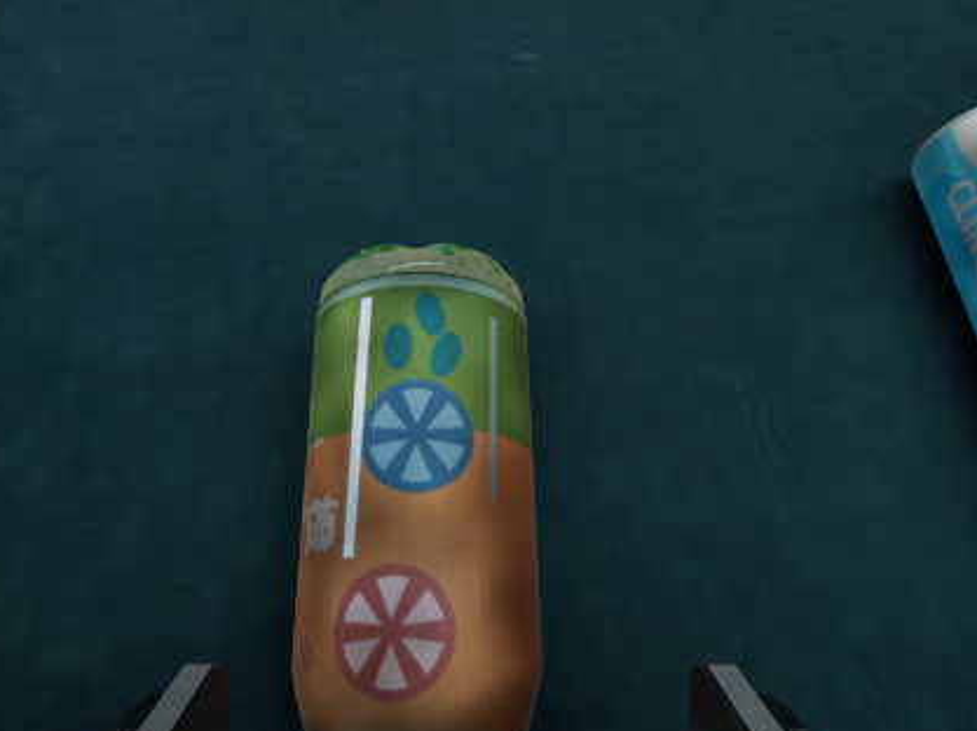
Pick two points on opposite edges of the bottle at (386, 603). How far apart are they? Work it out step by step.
Physical size ≈ 5.7 cm
Edges: (295, 605), (538, 600)
Size in pixels = √((538 − 295)² + (605 − 600)²) = 243 px
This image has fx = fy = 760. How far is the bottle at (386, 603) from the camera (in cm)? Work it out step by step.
Distance from the camera = focal length × physical size / size in pixels = 760 × 5.7 / 243 = 17.8 cm
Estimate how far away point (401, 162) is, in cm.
29.0
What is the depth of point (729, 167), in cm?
28.7
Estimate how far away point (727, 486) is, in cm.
23.6
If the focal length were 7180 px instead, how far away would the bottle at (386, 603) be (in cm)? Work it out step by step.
Distance from the camera = focal length × physical size / size in pixels = 7180 × 5.7 / 243 = 168.4 cm
